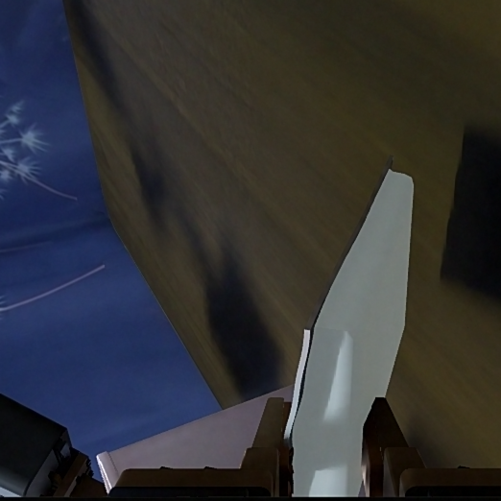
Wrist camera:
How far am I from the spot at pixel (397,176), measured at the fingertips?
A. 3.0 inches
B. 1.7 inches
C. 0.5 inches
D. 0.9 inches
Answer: A. 3.0 inches
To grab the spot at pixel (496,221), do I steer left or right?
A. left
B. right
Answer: B. right
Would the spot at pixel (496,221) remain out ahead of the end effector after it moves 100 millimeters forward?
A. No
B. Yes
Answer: A. No
